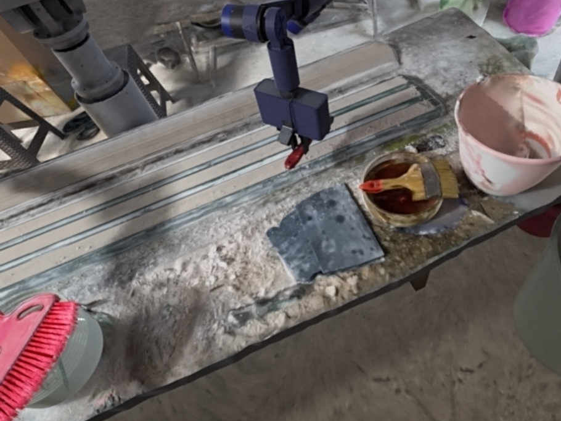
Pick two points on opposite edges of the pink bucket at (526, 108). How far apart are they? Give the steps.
True size ≈ 23.8 cm
Edges: (524, 74), (524, 189)
Size in the image = 189 - 74 = 115 px
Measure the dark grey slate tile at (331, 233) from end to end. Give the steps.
True size ≈ 19.4 cm
Edges: (284, 260), (363, 216)
Size in the image = √((363 - 284)² + (260 - 216)²) = 90 px
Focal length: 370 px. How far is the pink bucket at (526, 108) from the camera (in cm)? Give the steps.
Depth = focal length × true size / size in the image = 370 × 23.8 / 115 = 76.6 cm
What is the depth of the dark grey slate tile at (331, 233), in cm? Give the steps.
Depth = focal length × true size / size in the image = 370 × 19.4 / 90 = 79.8 cm
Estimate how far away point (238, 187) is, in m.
0.874
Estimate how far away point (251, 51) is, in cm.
247.9
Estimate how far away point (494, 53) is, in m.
1.072
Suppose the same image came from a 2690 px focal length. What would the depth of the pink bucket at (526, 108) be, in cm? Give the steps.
Depth = focal length × true size / size in the image = 2690 × 23.8 / 115 = 556.7 cm
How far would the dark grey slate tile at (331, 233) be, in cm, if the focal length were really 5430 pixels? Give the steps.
Depth = focal length × true size / size in the image = 5430 × 19.4 / 90 = 1170.5 cm
